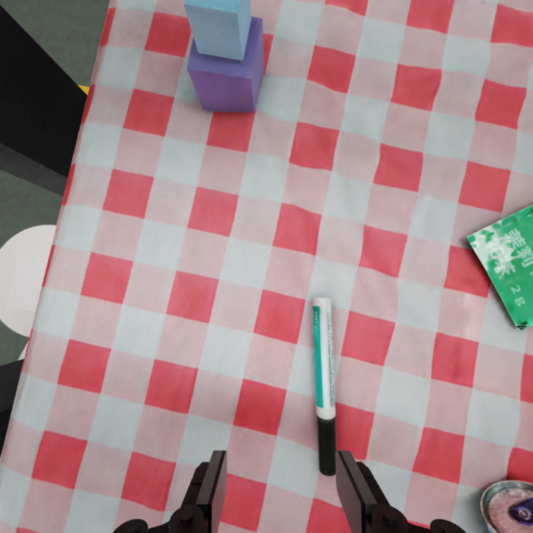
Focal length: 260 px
Relative distance to fingertips: is the white marker at pixel [327, 371] or the purple cube at pixel [246, 75] closer? Tell me briefly. -> the white marker
Is the closest approach of the TCP's axis to the black marker cap within 0.031 m? (Y/N) -> N
Distance from the jaw tips to the black marker cap along the approach axis (m)? Tell me briefly. -> Roughly 0.079 m.
How far left or right of the fingertips is point [271, 512] (m)? Tell me briefly. -> About 0.003 m to the left.
Which way to point [298, 491] from the tool tip, left or right? Tell me briefly. -> Right, as far as I can tell.
Up or down from the gripper's aim in the wrist cam: how far to point [271, 512] (m)? Tell me briefly. -> Roughly 0.099 m down.
Tell me whether point [174, 465] sits left of the fingers. (Y/N) -> Y
